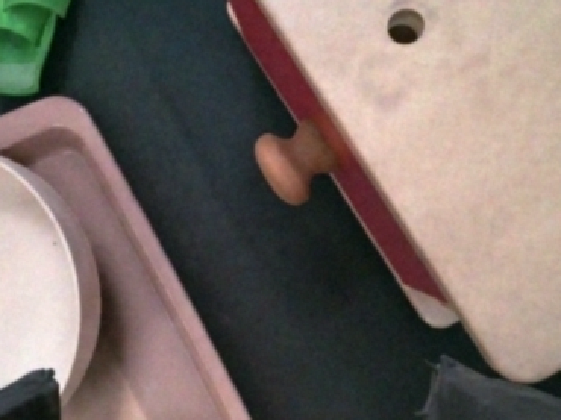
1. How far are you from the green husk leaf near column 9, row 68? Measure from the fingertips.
20.8 cm
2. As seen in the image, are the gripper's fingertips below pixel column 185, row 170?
yes
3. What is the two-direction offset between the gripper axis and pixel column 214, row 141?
0.7 cm to the left and 1.5 cm down
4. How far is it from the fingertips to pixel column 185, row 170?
16.6 cm
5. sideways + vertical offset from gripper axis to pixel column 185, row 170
1.8 cm to the left and 2.6 cm down
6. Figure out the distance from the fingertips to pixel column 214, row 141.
16.8 cm
